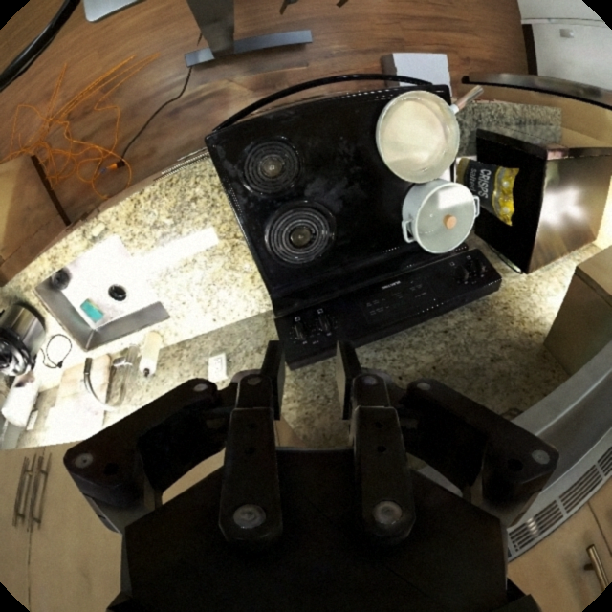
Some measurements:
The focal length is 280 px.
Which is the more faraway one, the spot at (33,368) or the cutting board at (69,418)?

The cutting board at (69,418).

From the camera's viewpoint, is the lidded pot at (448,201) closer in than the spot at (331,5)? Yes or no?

Yes.

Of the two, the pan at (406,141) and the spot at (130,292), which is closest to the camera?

The pan at (406,141).

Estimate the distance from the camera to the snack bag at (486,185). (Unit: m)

About 0.746 meters.

